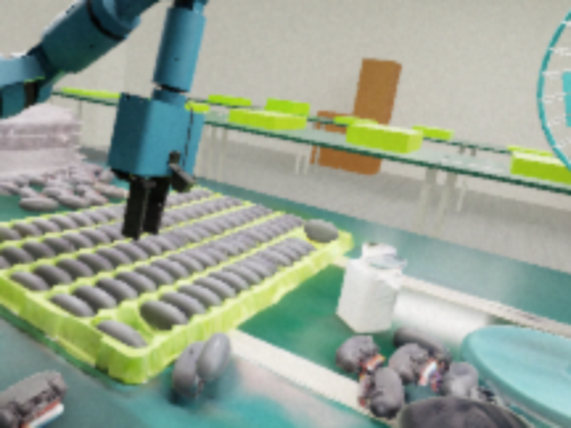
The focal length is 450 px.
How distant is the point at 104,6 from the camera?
480 millimetres

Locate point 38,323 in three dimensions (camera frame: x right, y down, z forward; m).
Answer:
(-0.260, 0.112, 0.431)

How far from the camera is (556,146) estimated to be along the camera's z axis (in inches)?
18.56

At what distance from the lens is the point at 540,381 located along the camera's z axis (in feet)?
1.664

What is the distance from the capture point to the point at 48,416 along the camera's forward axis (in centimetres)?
32.7

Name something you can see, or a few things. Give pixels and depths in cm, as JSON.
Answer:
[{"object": "green tray", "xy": [77, 328], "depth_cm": 41.8}, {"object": "grey lidded case", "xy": [6, 413], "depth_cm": 30.8}, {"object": "white plastic bottle", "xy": [381, 265], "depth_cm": 51.1}]

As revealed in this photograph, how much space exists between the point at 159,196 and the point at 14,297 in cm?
20.2

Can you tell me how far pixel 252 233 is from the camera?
76.6 centimetres

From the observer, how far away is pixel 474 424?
0.328 m

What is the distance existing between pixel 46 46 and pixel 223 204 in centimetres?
46.3

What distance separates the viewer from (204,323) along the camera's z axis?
0.469m

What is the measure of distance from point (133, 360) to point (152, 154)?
0.217 m

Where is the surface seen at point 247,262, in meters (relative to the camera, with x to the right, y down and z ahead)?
(-0.066, 0.068, 0.633)

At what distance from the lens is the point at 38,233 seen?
1.994 feet
